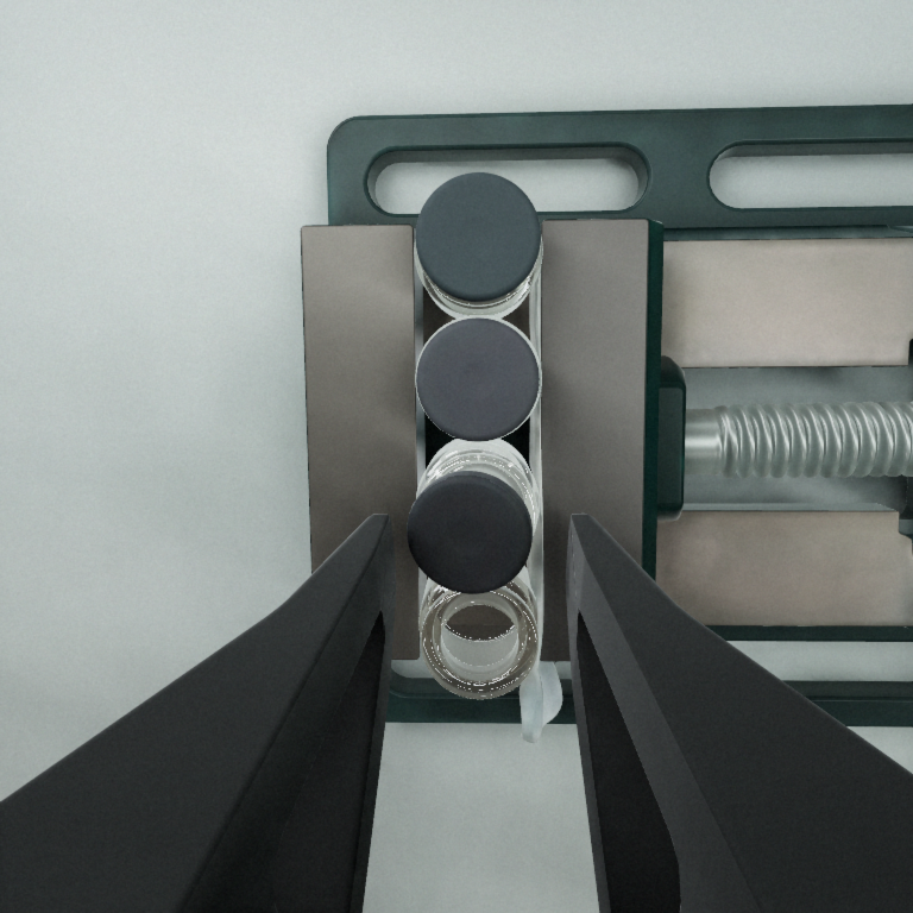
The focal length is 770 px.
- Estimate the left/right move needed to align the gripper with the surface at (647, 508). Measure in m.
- Roughly 0.029 m to the right.
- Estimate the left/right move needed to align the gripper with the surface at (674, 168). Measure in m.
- Roughly 0.039 m to the right.
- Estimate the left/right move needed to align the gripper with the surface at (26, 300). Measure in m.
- Roughly 0.105 m to the left.
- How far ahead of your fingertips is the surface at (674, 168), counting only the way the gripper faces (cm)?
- 7.8 cm or so.
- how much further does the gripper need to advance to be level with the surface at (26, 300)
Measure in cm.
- 7.4 cm ahead.
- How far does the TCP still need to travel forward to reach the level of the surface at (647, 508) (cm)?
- Approx. 1.7 cm.
